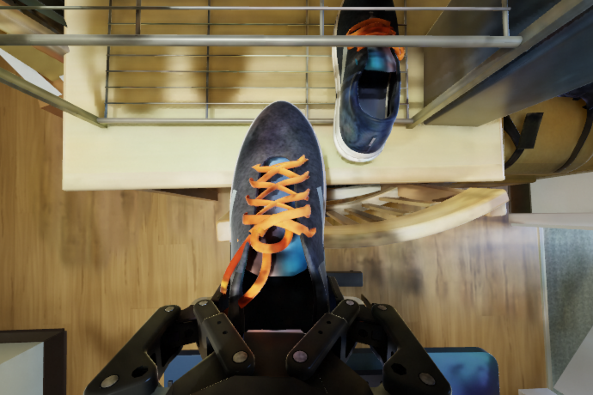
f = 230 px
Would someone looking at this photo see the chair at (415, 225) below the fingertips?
no

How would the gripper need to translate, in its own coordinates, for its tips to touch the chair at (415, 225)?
0.202 m right, 0.016 m up and 0.153 m forward

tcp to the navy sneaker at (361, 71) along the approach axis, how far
roughly 0.157 m

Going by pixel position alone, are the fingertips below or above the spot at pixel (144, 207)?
below

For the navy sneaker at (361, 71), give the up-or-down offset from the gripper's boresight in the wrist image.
0.238 m up

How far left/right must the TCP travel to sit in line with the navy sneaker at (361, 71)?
0.110 m right

